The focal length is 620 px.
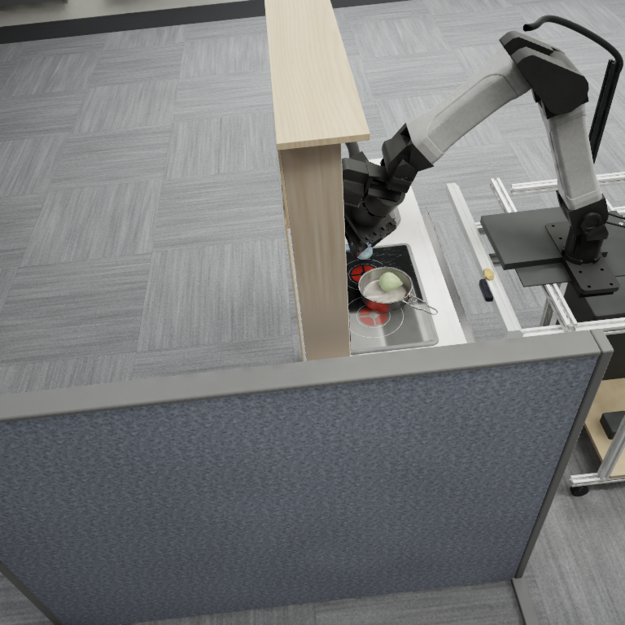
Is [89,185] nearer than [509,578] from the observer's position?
No

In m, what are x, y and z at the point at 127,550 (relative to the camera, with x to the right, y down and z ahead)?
(-0.341, 0.438, 1.150)

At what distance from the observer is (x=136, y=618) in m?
1.38

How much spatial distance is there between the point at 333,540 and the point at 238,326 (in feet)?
3.19

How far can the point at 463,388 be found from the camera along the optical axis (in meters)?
0.89

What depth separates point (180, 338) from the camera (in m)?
2.02

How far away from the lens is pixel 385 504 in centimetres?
111.0

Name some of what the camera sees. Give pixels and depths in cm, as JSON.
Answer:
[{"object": "silver cooking pot", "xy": [370, 283], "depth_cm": 118.8}]

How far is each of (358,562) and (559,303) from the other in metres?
0.65

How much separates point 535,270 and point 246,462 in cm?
64.6

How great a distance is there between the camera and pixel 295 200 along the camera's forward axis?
82.6cm

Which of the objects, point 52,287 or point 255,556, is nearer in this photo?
point 255,556

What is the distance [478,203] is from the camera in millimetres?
2417

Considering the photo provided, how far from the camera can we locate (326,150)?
77.4 centimetres

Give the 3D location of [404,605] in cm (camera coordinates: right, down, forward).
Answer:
(20.5, 65.1, 139.0)

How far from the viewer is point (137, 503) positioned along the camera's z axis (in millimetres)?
1036

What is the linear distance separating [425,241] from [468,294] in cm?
84.7

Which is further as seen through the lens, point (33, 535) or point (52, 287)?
point (52, 287)
